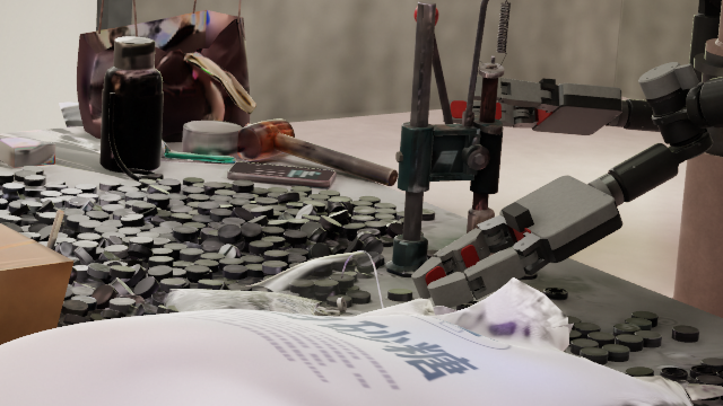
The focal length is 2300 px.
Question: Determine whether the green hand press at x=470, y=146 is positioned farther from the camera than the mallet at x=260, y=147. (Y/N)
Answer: N

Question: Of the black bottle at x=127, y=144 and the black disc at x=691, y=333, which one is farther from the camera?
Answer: the black bottle

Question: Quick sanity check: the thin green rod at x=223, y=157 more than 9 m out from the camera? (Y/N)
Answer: N

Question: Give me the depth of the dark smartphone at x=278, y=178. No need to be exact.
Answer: 3.7 m

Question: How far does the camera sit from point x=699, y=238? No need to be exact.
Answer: 3.4 m

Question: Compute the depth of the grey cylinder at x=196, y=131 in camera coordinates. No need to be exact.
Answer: 3.8 m

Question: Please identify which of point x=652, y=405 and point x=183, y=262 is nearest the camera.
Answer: point x=652, y=405

